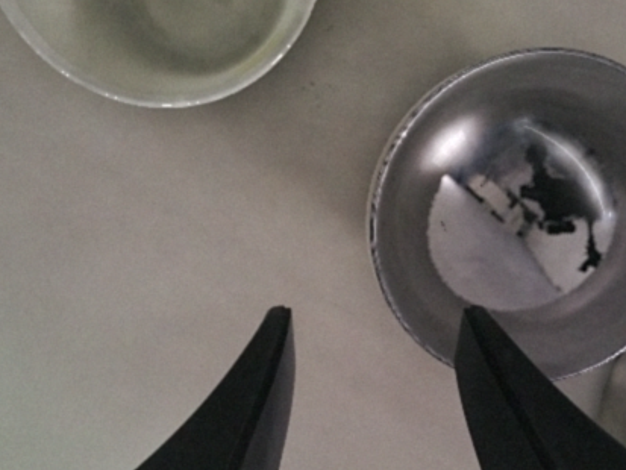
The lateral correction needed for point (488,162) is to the right.
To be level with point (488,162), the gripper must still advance 121 millimeters.
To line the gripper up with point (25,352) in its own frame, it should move 190 millimeters to the left and 97 millimeters down.
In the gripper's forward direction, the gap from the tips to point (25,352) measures 81 millimeters.
